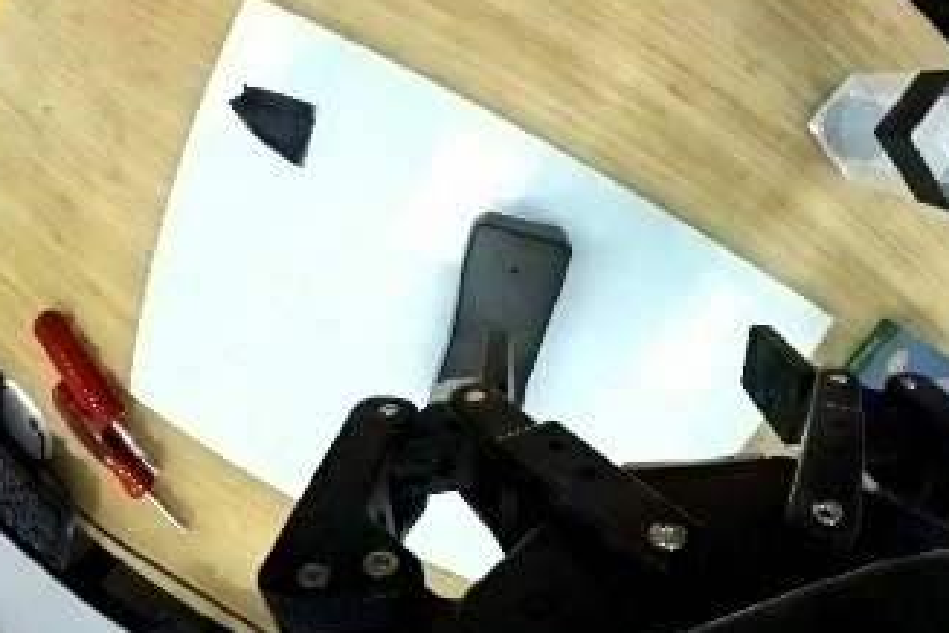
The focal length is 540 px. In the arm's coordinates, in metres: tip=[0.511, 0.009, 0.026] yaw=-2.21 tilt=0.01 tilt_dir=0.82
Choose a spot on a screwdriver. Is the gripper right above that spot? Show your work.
Screwdriver: at (114, 448)
Spot straight below the gripper: (591, 249)
Offset right in the image ≈ -0.358 m
Offset up in the image ≈ -0.158 m
Image right, in the arm's axes = (cos(yaw), sin(yaw)) = (cos(-2.21), sin(-2.21)) = (-0.597, -0.803)
Image up, in the arm's axes = (-sin(yaw), cos(yaw)) = (0.803, -0.597)
Move = offset right × image right + offset up × image up = -0.358 × (-0.597, -0.803) + (-0.158) × (0.803, -0.597) = (0.087, 0.382) m
Goal = tip + move = (0.511, 0.009) + (0.087, 0.382) = (0.598, 0.391) m
Length of the move = √(0.087² + 0.382²) = 0.392 m
Lined up (within 0.02 m)? 0.392 ≥ 0.02, so no
